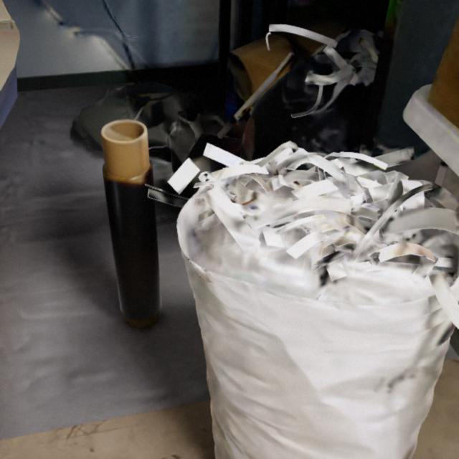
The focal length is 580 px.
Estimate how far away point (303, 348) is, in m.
0.77
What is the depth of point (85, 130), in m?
2.03
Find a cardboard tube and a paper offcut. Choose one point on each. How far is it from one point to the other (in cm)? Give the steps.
Cardboard tube: at (143, 254), depth ≈ 131.0 cm
Paper offcut: at (402, 247), depth ≈ 73.2 cm
Difference in the image plane ≈ 41.3 cm
Depth difference = 131.0 − 73.2 = 57.8 cm
Total distance = √(difference in the image plane² + depth difference²) = √(41.3² + 57.8²) = 71.0 cm
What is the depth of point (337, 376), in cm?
79.2
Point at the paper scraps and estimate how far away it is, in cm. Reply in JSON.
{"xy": [294, 206], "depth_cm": 77.4}
